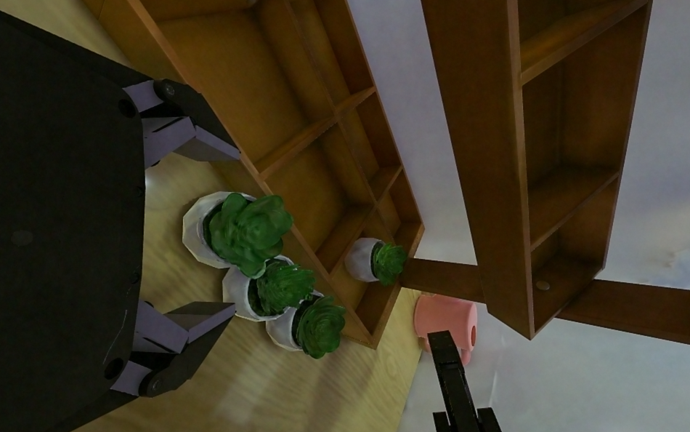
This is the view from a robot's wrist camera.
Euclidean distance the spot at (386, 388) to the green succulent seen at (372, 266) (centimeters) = 28.8
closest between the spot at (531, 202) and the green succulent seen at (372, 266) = spot at (531, 202)
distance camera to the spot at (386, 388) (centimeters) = 46.0
